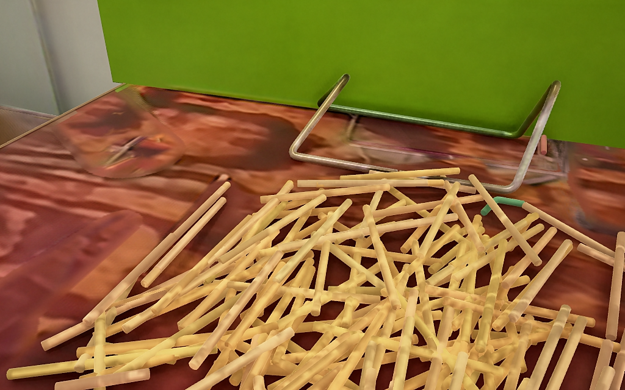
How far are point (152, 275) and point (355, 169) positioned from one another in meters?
0.15

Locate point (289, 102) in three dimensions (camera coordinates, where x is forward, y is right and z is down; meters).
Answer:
(0.406, -0.018, -0.075)

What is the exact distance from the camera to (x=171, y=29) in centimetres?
39.7

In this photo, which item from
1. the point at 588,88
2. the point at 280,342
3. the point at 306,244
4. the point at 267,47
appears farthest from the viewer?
the point at 267,47

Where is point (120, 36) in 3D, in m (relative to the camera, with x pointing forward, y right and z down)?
(0.412, -0.157, -0.130)

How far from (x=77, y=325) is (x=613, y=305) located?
0.748ft

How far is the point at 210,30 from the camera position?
0.39m

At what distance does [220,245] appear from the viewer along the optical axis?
23.8cm

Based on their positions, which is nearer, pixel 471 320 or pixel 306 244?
pixel 471 320

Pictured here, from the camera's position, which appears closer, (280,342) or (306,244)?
(280,342)

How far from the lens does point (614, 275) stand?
0.24m

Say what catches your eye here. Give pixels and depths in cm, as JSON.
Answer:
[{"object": "yellow stick", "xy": [549, 345], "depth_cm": 19.3}]

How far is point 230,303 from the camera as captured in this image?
213mm

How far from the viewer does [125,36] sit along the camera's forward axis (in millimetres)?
411

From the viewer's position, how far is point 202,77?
1.357 feet

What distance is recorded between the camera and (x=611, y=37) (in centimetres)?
32.4

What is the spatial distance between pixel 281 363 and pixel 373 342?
0.04m

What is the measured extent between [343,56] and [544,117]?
5.91 inches
